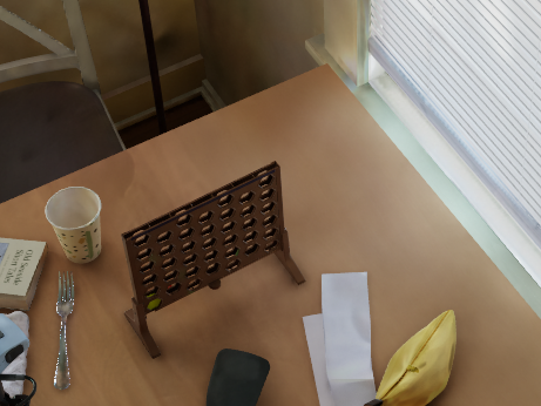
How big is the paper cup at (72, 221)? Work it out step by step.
True size ≈ 12.5 cm
Edges: (72, 186), (72, 261)
Size in the image = 261 - 186 = 75 px
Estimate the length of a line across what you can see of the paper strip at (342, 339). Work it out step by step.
True size ≈ 7.2 cm
Edges: (324, 341), (370, 337)
Size in the image = √((370 - 324)² + (341 - 337)²) = 46 px
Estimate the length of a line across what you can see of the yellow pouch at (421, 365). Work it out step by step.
True size ≈ 8.7 cm
Edges: (396, 351), (448, 380)
Size in the image = √((448 - 396)² + (380 - 351)²) = 60 px
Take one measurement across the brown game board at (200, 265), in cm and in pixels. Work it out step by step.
True size ≈ 26.4 cm
Edges: (131, 299), (283, 226)
Size in the image = √((283 - 131)² + (299 - 226)²) = 169 px
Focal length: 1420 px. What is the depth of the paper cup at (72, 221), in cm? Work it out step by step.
Distance from the camera = focal length × true size / size in the image = 1420 × 12.5 / 75 = 236.7 cm
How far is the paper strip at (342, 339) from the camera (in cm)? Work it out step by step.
Distance from the camera = focal length × true size / size in the image = 1420 × 7.2 / 46 = 222.3 cm
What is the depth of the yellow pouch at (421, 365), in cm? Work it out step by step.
Distance from the camera = focal length × true size / size in the image = 1420 × 8.7 / 60 = 205.9 cm
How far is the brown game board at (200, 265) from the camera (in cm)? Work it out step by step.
Distance from the camera = focal length × true size / size in the image = 1420 × 26.4 / 169 = 221.8 cm
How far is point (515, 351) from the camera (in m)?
2.152
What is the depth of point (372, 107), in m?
2.544
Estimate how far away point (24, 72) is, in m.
2.937
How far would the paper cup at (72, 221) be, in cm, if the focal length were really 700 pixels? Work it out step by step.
Distance from the camera = focal length × true size / size in the image = 700 × 12.5 / 75 = 116.7 cm
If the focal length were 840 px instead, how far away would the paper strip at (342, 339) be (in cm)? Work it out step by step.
Distance from the camera = focal length × true size / size in the image = 840 × 7.2 / 46 = 131.5 cm
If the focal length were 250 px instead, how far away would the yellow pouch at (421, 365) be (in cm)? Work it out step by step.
Distance from the camera = focal length × true size / size in the image = 250 × 8.7 / 60 = 36.2 cm
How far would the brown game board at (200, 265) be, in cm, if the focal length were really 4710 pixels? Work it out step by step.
Distance from the camera = focal length × true size / size in the image = 4710 × 26.4 / 169 = 735.8 cm
